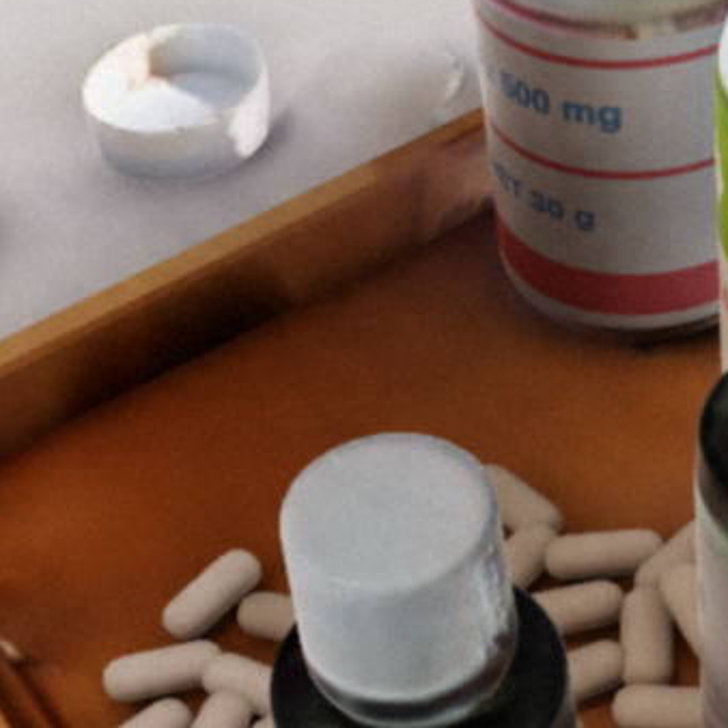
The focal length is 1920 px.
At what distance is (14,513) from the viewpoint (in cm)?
32.7

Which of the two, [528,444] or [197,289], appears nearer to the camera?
[528,444]

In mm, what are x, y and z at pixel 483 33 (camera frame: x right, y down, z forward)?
(19, -53, 314)

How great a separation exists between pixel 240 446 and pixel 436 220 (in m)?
0.064

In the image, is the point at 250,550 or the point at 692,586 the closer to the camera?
the point at 692,586

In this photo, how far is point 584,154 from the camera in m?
0.311

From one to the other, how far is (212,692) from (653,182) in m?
0.108

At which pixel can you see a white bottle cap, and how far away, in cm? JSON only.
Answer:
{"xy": [147, 85], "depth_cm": 42.6}

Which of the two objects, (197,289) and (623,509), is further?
(197,289)

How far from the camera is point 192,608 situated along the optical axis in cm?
29.8

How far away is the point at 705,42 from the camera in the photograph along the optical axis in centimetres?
29.6

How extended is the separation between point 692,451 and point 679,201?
0.134 ft

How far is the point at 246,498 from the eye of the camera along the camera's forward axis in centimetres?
32.2

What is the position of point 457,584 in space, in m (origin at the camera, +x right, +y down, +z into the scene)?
(0.008, 0.019, 0.161)

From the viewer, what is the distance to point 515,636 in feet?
0.569

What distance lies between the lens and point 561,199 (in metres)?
0.320

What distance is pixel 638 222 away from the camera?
0.317 meters

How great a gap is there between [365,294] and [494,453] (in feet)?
0.164
